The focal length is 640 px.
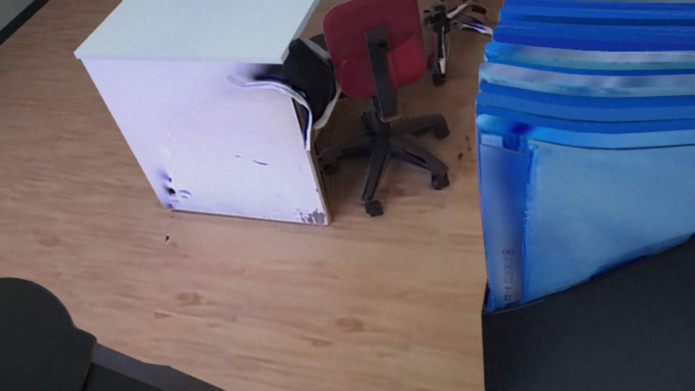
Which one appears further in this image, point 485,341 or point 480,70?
point 485,341

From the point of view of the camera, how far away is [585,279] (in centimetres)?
39.6

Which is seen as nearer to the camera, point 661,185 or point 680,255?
point 661,185

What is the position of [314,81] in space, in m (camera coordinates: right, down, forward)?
(-0.101, -0.348, 1.935)

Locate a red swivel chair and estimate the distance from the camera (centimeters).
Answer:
[385, 32], 189.0 centimeters

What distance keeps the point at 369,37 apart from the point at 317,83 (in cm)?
21.0

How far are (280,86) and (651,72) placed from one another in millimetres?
1598

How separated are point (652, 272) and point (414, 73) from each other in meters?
1.72

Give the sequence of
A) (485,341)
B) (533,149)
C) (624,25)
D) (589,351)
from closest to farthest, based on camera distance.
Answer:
(533,149) < (624,25) < (589,351) < (485,341)

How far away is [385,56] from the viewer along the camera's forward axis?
1.94 m

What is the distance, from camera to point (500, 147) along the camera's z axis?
32.6cm

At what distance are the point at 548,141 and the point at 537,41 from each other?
0.09 metres

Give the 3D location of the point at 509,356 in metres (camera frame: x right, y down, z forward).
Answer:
(0.128, 0.127, 0.504)

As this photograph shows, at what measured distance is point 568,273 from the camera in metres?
0.40

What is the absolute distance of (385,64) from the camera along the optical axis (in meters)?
1.96

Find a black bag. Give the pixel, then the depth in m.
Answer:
(301, 66), 1.910 m

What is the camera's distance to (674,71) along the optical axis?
33.6 cm

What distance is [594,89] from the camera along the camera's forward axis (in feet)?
1.09

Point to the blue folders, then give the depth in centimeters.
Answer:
[571,39], 36.4 centimeters

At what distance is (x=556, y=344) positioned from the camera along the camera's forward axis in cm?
46.8
